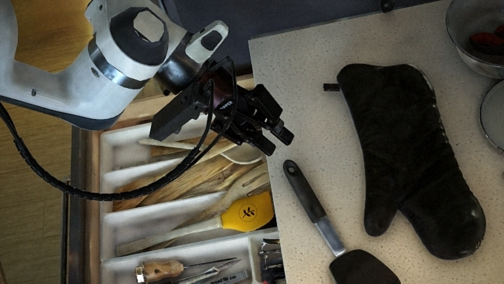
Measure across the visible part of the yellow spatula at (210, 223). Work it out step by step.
True size ≈ 30.9 cm
Opposite edges: (116, 248), (272, 207)
Size in pixels = √((272 - 116)² + (248 - 207)²) = 161 px
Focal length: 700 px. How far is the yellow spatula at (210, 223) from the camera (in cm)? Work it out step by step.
Depth = focal length · true size / size in pixels = 700 · 30.9 / 161 = 134.3 cm
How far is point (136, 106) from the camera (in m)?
1.42
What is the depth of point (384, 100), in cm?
117.3
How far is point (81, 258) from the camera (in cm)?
122.4
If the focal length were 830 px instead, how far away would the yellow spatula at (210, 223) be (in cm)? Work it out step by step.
Depth = focal length · true size / size in pixels = 830 · 30.9 / 161 = 159.3 cm
